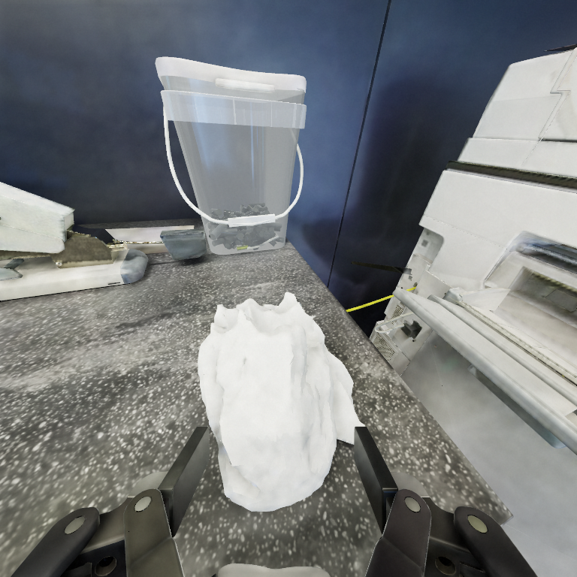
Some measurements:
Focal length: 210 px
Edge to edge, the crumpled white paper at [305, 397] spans 12.2 cm.
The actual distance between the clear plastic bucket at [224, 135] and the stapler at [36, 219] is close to 24.8 cm.
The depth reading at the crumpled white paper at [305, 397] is 12.4 cm.
